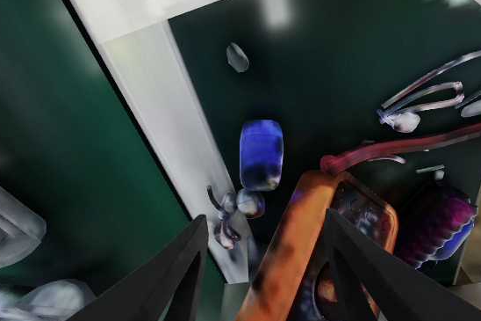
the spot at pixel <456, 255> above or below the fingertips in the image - Below.
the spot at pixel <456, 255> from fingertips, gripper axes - Right 8.2 inches, down 5.7 inches, forward 4.0 inches.
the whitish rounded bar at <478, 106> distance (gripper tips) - 6.8 inches.
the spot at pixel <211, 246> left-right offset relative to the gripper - Left 2.1 inches.
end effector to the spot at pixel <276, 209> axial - 3.7 inches.
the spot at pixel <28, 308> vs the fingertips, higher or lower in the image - Lower.
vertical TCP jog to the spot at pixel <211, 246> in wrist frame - Down 5.4 inches.
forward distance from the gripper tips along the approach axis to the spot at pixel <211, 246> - 3.9 inches.
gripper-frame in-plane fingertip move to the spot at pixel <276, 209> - Right 0.5 inches, down 3.2 inches.
